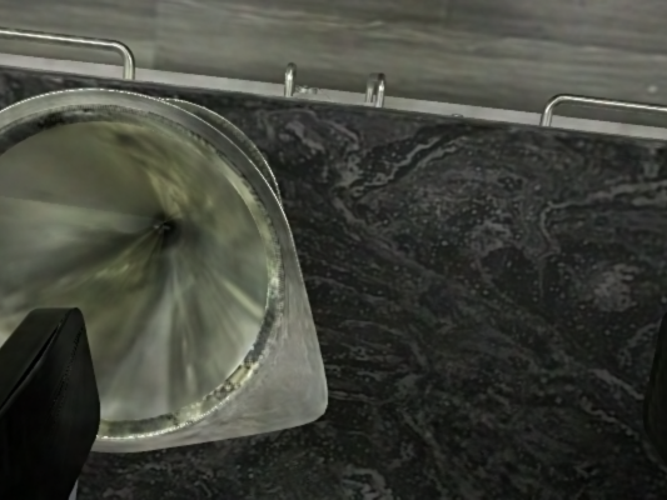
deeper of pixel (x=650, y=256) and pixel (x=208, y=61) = pixel (x=208, y=61)
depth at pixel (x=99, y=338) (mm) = 231
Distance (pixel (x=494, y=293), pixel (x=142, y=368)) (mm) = 222
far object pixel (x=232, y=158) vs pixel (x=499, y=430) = pixel (x=499, y=430)
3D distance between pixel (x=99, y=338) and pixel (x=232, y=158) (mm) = 88
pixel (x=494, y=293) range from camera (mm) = 383
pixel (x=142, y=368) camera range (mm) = 225
